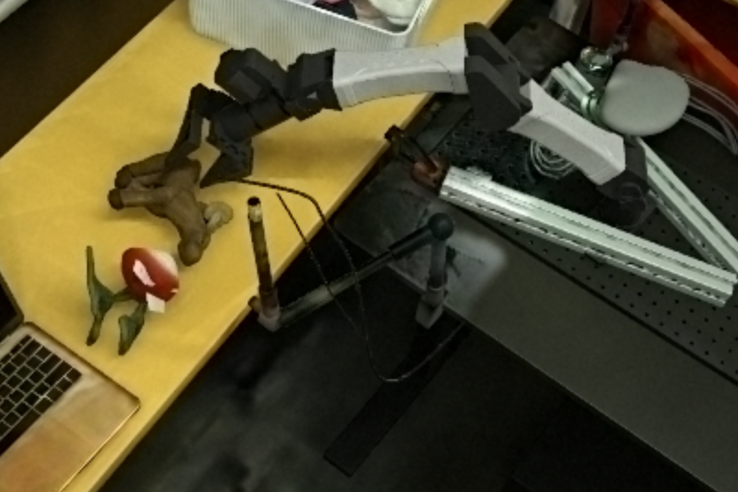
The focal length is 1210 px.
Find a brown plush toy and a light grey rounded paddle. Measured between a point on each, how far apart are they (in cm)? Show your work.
Brown plush toy: pixel (176, 209), depth ~ 176.4 cm
Light grey rounded paddle: pixel (629, 104), depth ~ 190.2 cm
Offset in the image plane ~ 71.1 cm
Depth offset = 190.2 - 176.4 = 13.8 cm
Distance = sqrt(offset in the image plane**2 + depth offset**2) = sqrt(71.1**2 + 13.8**2) = 72.4 cm
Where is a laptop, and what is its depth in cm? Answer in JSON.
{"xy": [21, 463], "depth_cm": 158.2}
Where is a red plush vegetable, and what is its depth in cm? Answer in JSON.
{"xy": [156, 265], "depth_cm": 169.5}
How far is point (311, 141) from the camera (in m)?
1.940
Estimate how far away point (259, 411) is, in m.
2.498
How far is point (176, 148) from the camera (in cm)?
175.2
